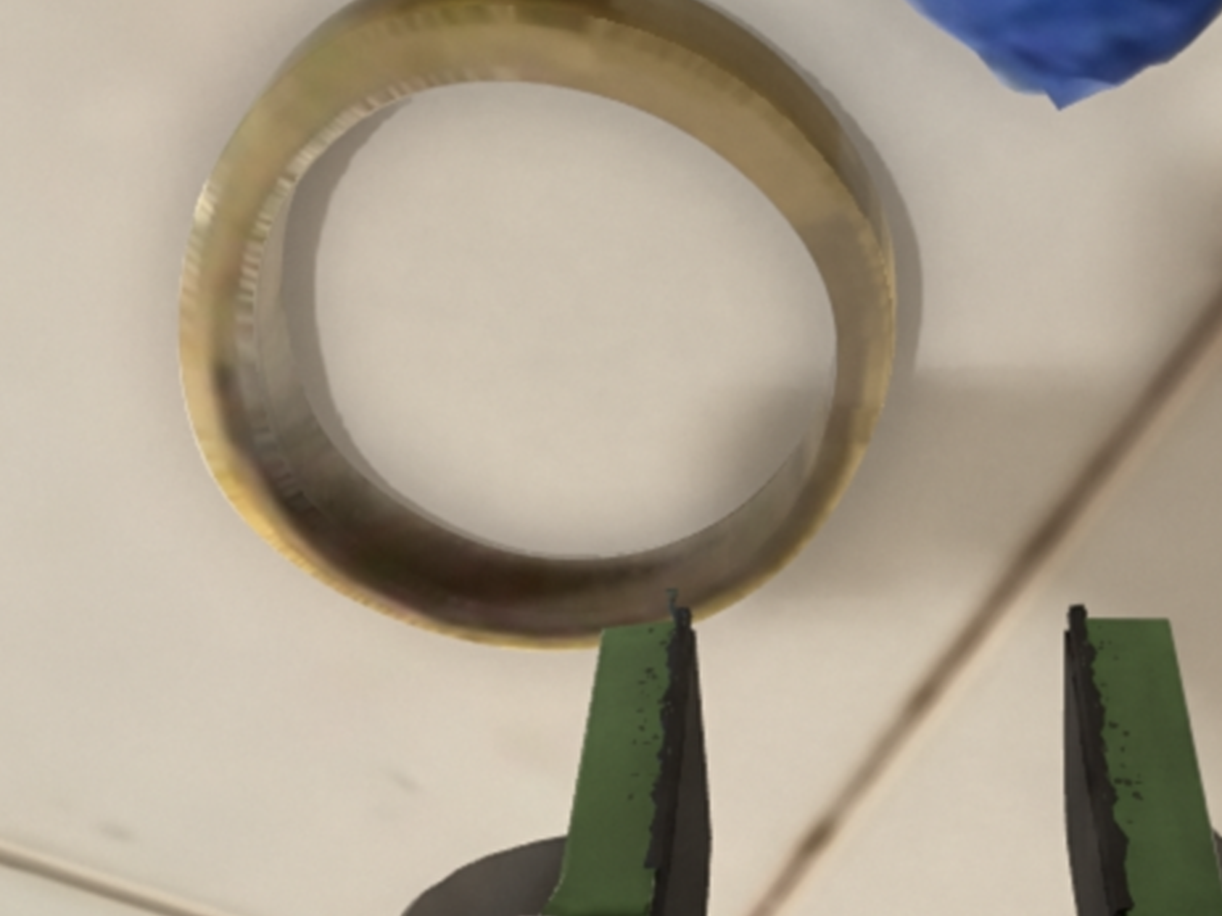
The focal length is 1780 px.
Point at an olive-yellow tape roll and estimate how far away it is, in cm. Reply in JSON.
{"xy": [286, 460], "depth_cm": 21.4}
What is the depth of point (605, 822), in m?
0.13
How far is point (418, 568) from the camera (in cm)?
22.4
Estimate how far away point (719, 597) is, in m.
0.22
